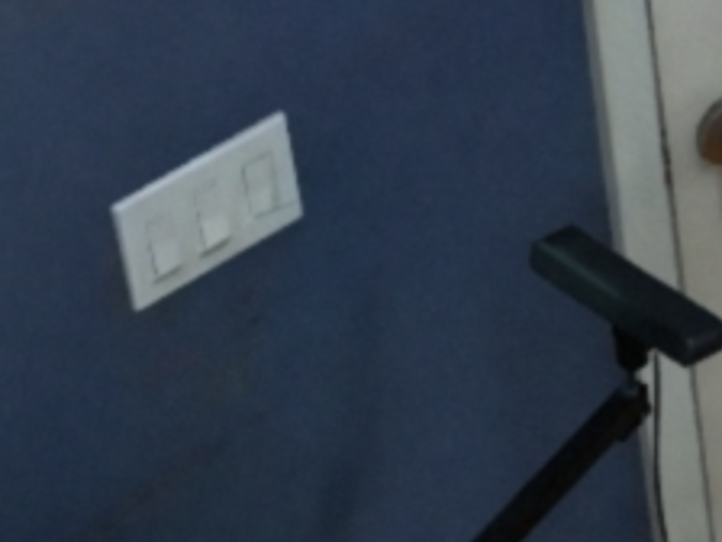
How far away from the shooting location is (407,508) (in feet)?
15.441

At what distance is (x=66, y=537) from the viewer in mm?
4470

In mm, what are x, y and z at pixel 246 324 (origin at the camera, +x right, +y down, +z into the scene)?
(-91, 42, 4465)

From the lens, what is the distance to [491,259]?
460.2 centimetres

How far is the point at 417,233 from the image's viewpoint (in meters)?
4.531

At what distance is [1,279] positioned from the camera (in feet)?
14.014

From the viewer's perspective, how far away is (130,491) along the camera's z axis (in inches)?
176.66

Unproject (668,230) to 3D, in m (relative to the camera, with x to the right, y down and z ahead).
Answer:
(0.259, -0.034, 4.710)

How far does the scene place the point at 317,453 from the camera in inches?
181.09

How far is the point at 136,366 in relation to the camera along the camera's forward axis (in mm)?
4414

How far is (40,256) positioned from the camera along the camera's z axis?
14.054 feet
